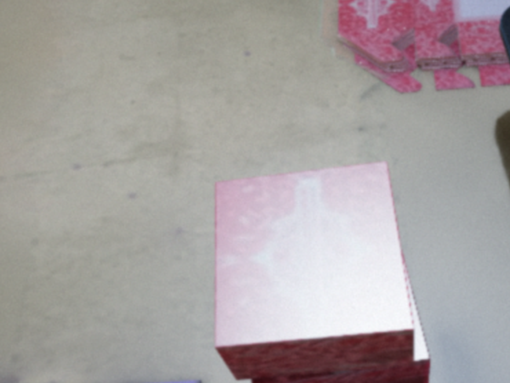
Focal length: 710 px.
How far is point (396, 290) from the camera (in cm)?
50.2
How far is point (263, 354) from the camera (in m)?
0.517
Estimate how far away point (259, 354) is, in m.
0.517
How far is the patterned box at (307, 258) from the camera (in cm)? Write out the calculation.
Physical size ~ 15.7 cm
Edges: (300, 170), (317, 373)
Apparent size = sqrt((317 - 300)**2 + (373 - 170)**2) = 204 px
Distance = focal length * physical size / apparent size = 710 * 15.7 / 204 = 54.6 cm
